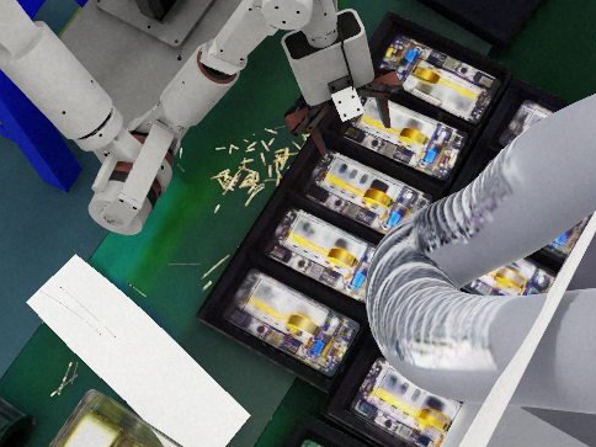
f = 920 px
* **est. distance pixel (374, 434) to the black tray seen at (499, 124):** 417 mm
* **est. distance the phone board seen at (264, 320) to the white sheet seen at (201, 403):** 125 mm
* **est. distance pixel (450, 5) to pixel (404, 192):** 277 mm
* **est. distance pixel (65, 310) to pixel (219, 389):** 225 mm
* **est. distance pixel (101, 95) to pixel (291, 0):** 293 mm
* **lens-to-phone board seen at (264, 320) distance:** 1139 mm
* **camera range to pixel (291, 0):** 823 mm
